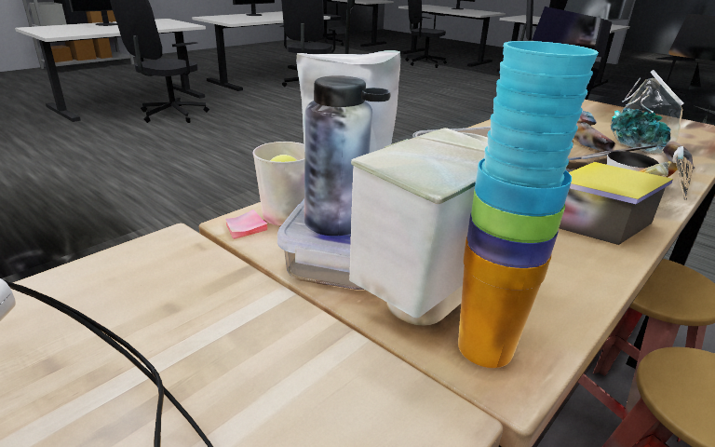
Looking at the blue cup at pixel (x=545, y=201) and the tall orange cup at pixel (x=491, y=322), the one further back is the tall orange cup.
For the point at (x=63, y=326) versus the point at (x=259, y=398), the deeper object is the point at (x=63, y=326).
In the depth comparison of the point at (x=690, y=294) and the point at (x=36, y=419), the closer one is the point at (x=36, y=419).
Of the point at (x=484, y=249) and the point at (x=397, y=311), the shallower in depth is the point at (x=484, y=249).
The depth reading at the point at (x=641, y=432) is 115.3cm.
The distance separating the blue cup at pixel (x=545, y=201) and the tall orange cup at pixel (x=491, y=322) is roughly 15.2cm.
